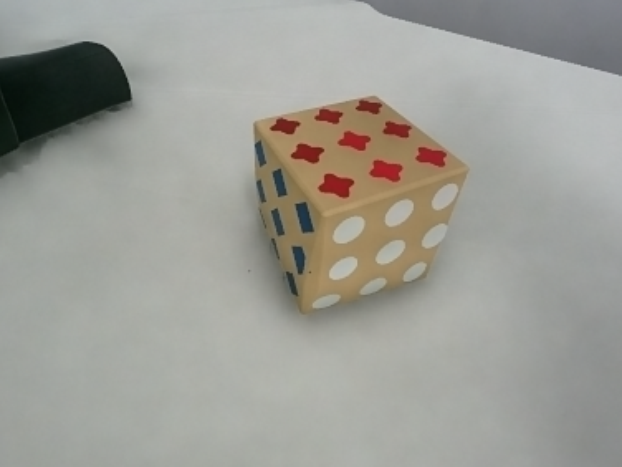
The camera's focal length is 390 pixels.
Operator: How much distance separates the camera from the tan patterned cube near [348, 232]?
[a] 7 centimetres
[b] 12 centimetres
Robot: b
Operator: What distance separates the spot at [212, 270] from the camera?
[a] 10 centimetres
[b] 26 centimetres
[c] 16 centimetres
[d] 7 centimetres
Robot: c
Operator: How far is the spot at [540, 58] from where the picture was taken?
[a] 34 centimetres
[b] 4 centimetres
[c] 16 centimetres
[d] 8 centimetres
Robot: a
